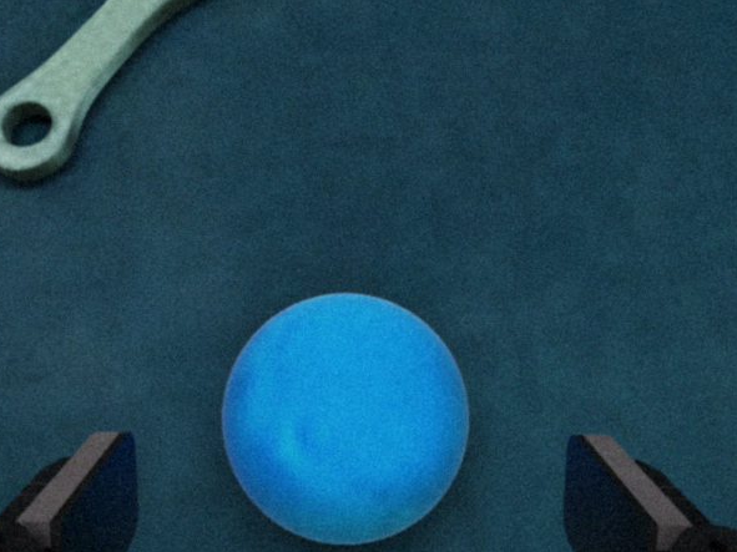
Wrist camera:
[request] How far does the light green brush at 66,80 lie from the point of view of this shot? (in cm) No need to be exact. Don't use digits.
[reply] Twenty-four centimetres
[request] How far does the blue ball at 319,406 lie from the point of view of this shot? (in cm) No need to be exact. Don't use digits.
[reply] Sixteen centimetres
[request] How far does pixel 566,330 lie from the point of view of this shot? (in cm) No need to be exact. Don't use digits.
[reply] Twenty-three centimetres
